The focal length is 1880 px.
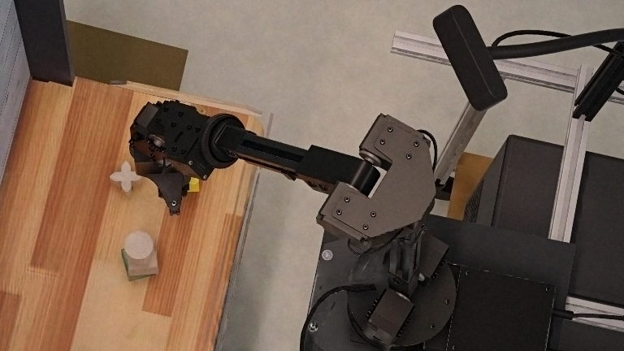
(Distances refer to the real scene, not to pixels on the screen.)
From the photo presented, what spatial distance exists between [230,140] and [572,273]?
0.525 metres

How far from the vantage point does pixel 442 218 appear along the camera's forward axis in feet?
6.178

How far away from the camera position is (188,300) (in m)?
1.882

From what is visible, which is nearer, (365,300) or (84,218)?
(365,300)

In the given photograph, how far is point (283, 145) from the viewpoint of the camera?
5.155 ft

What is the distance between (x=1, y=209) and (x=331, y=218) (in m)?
0.528

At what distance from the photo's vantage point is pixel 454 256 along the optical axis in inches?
73.80

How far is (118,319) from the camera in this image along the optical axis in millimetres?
1872

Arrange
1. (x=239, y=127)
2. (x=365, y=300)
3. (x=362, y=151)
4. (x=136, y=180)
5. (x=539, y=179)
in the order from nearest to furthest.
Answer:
(x=362, y=151)
(x=239, y=127)
(x=365, y=300)
(x=136, y=180)
(x=539, y=179)

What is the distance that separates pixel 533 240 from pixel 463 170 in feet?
1.461

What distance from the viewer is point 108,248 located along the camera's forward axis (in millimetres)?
1890

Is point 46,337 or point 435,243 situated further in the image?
point 46,337

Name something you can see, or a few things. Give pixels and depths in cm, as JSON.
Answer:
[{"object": "wooden plus", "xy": [129, 178], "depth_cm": 188.4}, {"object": "wooden cylinder", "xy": [135, 249], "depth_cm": 180.1}, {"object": "wooden cube", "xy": [134, 270], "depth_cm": 183.0}]

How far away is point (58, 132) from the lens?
1.916 meters

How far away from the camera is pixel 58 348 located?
1860mm

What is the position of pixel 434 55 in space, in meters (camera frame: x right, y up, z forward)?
(0.127, 0.125, 1.962)

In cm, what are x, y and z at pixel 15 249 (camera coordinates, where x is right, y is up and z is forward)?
(-29.7, -7.4, 188.2)

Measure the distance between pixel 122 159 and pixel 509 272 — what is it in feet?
1.336
